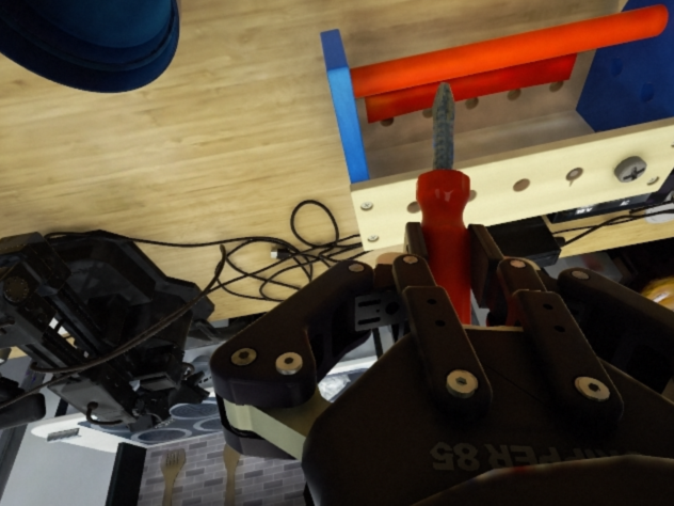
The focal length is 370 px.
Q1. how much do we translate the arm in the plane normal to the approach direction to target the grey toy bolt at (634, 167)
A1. right by 0.153 m, then up by 0.007 m

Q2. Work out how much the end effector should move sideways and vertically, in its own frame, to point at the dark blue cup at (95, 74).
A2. left by 0.169 m, then up by 0.068 m

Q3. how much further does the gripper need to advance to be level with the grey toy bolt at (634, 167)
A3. 0.113 m

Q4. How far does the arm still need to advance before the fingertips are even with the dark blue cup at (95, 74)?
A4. 0.043 m

